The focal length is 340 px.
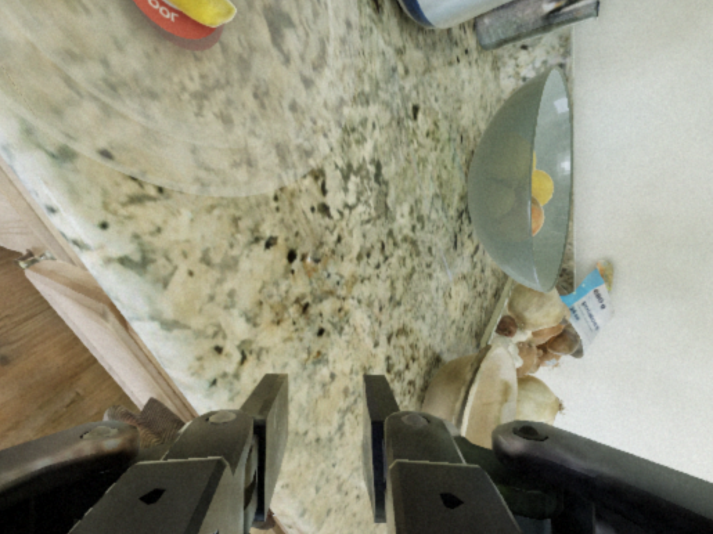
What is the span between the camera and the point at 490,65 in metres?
0.547

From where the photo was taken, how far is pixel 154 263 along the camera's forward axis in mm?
172

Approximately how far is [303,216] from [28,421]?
103.2 centimetres

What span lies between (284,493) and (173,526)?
27.5 centimetres

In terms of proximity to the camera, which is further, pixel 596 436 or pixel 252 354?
pixel 596 436

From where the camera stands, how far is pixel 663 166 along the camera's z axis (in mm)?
555

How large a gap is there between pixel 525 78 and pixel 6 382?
125.7 centimetres

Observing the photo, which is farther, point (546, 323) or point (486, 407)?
point (546, 323)

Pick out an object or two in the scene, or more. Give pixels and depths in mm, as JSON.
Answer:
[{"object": "fruit bowl", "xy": [543, 130], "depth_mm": 563}]

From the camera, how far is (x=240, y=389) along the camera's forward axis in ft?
0.720

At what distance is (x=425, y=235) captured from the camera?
1.351 feet

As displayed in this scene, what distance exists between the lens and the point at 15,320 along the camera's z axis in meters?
0.767

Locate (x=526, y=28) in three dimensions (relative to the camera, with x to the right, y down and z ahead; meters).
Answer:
(0.223, -0.316, 0.465)

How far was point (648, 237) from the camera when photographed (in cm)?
61.8

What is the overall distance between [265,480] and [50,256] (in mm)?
396

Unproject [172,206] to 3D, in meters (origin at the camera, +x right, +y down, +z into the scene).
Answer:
(-0.099, -0.032, 0.178)

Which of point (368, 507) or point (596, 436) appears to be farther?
point (596, 436)

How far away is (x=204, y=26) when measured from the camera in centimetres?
17.2
